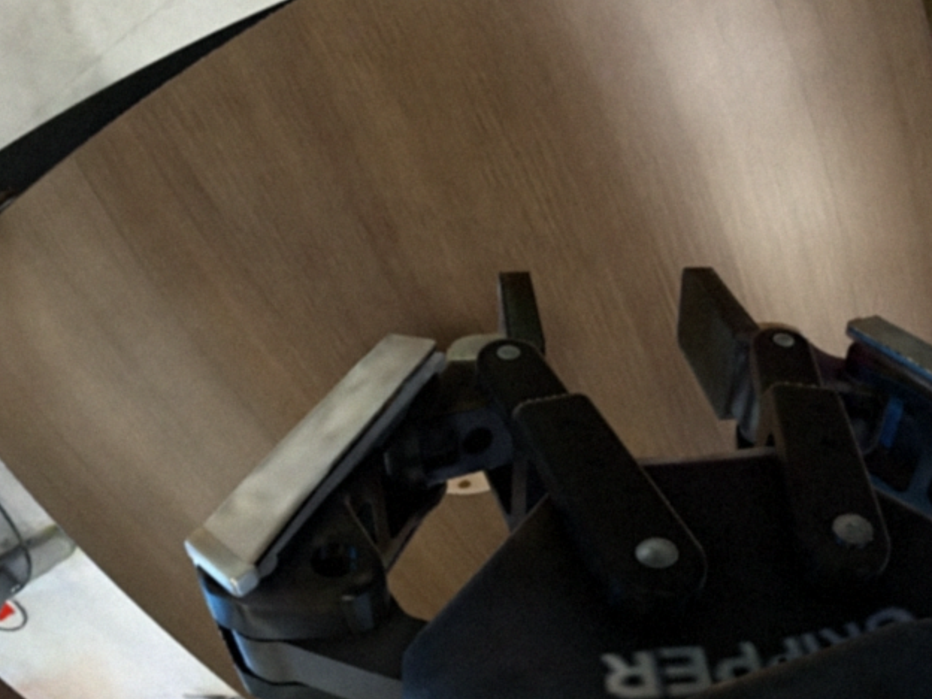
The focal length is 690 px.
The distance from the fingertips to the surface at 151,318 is 17.7 cm.
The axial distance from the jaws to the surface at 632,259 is 6.9 cm.
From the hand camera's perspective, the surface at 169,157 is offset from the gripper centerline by 2.4 cm up.
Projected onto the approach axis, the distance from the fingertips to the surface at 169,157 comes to 6.9 cm.
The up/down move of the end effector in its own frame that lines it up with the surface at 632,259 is 1.7 cm down.
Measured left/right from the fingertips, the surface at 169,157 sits 13.8 cm left.
